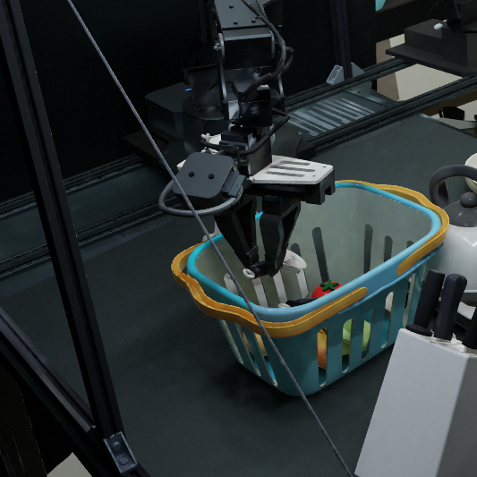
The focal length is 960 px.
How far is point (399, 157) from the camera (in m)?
1.412
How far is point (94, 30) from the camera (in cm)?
144.0
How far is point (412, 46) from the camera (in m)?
1.749
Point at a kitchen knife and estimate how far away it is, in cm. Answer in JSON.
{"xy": [447, 302], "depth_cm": 79.3}
